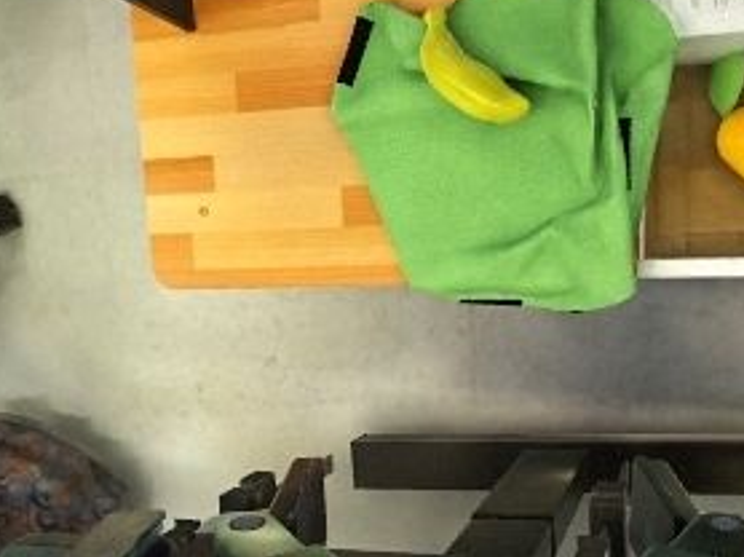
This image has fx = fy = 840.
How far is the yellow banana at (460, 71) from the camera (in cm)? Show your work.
True size ≈ 8.1 cm
Edges: (425, 33), (507, 122)
Apparent size = sqrt((507 - 425)^2 + (122 - 33)^2) = 121 px
Depth = focal length * true size / apparent size = 840 * 8.1 / 121 = 56.2 cm
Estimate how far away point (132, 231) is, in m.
1.359
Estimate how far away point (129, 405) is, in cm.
141.4
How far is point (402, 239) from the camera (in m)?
0.636
